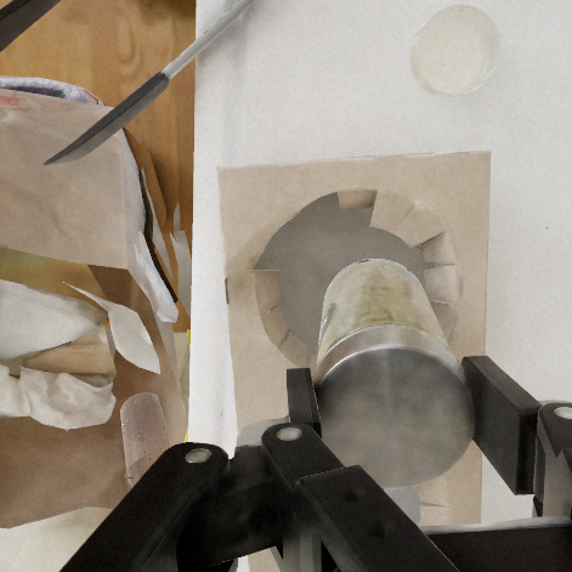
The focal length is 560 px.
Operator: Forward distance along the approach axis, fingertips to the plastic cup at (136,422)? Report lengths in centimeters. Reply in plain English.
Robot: The axial distance from the jaws to the plastic cup at (136,422) is 33.6 cm.
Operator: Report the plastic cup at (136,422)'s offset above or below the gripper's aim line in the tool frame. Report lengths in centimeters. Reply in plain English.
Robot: For the arm to point straight at the plastic cup at (136,422), its up/down shift in the tool frame is 17.7 cm down.
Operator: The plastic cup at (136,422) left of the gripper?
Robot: Yes.
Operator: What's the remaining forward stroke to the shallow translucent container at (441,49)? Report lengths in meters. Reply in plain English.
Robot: The remaining forward travel before the fingers are even with the shallow translucent container at (441,49) is 0.147 m.
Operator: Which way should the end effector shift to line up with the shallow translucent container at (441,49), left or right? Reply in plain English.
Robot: With the gripper as reference, the shallow translucent container at (441,49) sits to the right.
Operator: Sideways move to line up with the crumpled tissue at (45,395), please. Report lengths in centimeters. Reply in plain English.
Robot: To line the gripper up with the crumpled tissue at (45,395), it needs to move 23.9 cm left.
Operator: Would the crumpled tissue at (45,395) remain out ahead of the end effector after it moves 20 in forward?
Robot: No.
